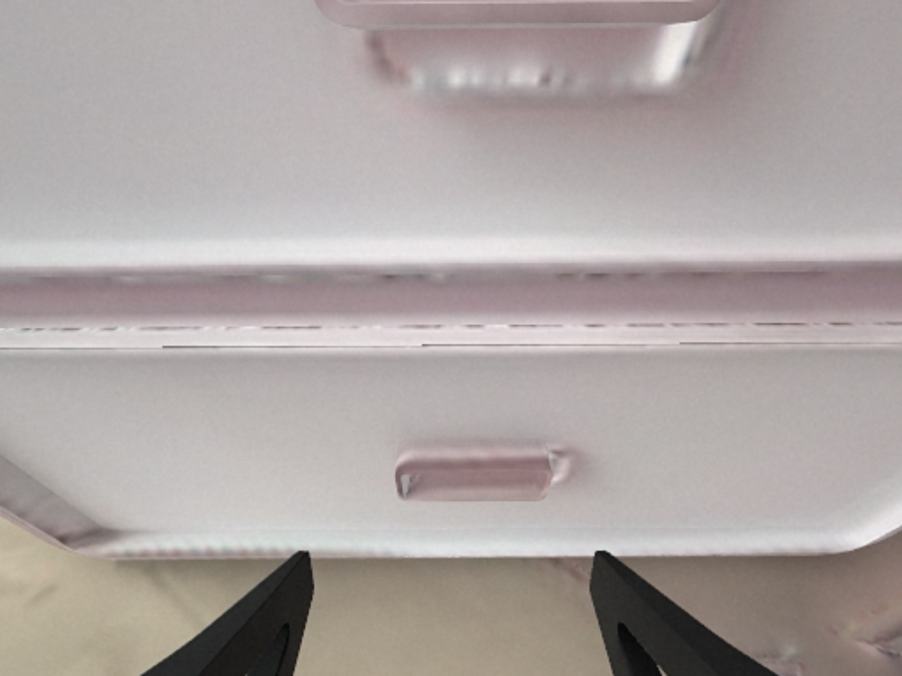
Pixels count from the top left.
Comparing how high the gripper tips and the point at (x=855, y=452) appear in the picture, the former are lower.
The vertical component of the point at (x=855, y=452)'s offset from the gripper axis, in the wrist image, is 1.8 centimeters up.
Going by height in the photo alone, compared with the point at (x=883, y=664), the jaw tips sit higher.
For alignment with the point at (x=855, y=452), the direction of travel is right.
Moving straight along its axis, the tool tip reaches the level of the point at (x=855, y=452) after 2.7 centimeters.
